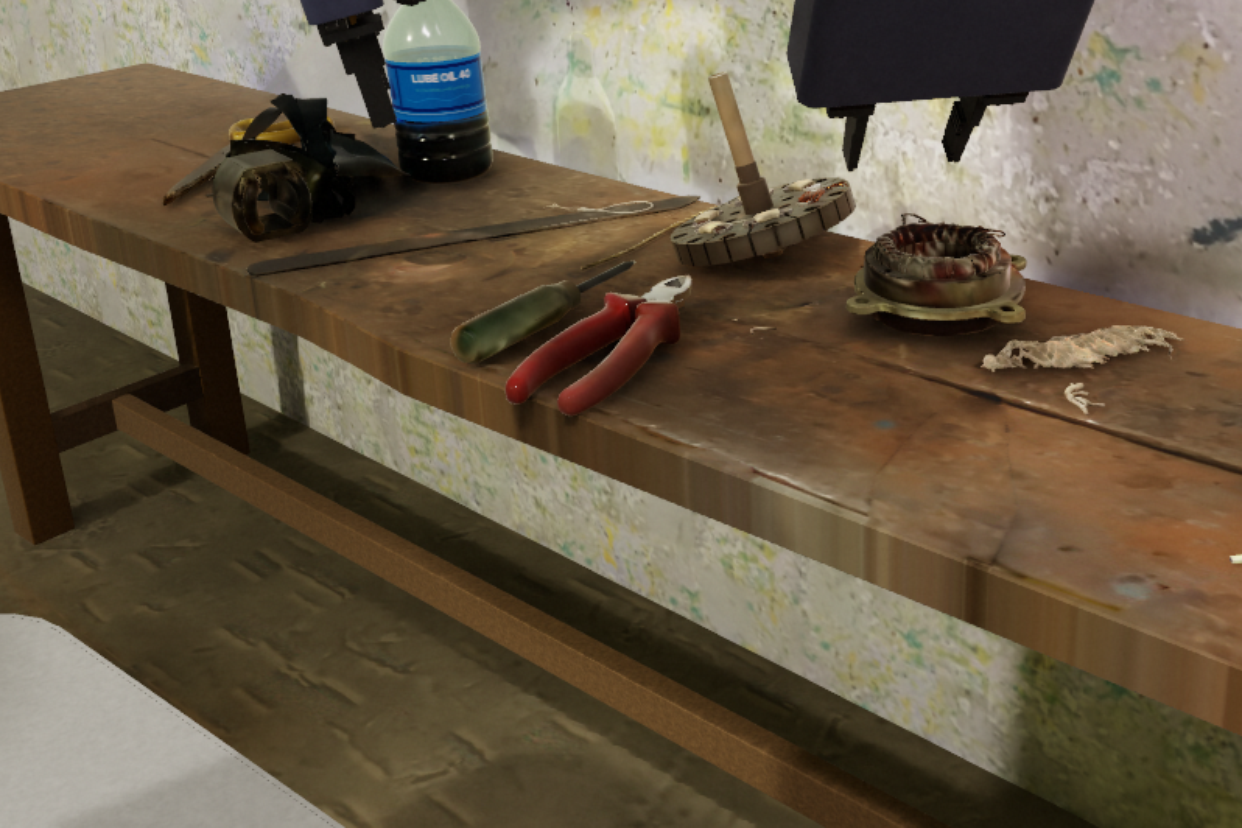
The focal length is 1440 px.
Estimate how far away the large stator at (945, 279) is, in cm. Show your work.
Actual size ≈ 10.0 cm
Edges: (864, 264), (1024, 294)
Size in pixels = √((1024 - 864)² + (294 - 264)²) = 163 px
Distance = focal length × actual size / size in pixels = 1440 × 10.0 / 163 = 88.3 cm
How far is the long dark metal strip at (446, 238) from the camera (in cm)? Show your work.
Actual size ≈ 34.1 cm
Edges: (246, 270), (698, 199)
Size in pixels = √((698 - 246)² + (270 - 199)²) = 458 px
Distance = focal length × actual size / size in pixels = 1440 × 34.1 / 458 = 107.2 cm
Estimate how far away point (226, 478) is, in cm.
149.7
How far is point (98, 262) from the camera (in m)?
2.168
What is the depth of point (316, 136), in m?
1.204
